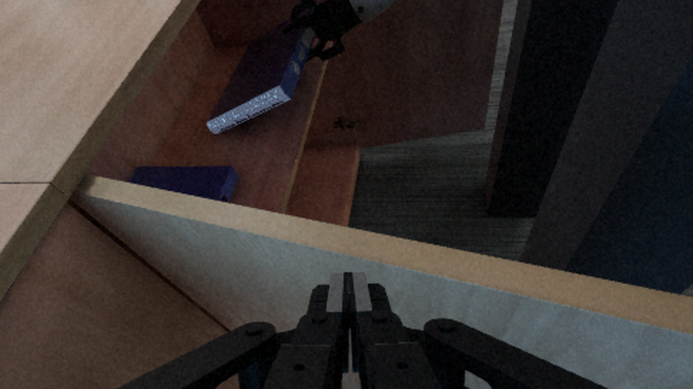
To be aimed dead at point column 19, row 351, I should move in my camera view down.
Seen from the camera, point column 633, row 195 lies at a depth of 351 mm.
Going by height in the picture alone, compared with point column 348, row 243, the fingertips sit lower.
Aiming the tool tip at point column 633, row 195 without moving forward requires 260 mm right and 5 mm up.
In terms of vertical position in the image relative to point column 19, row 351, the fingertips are further up.
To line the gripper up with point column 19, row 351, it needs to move 221 mm left.
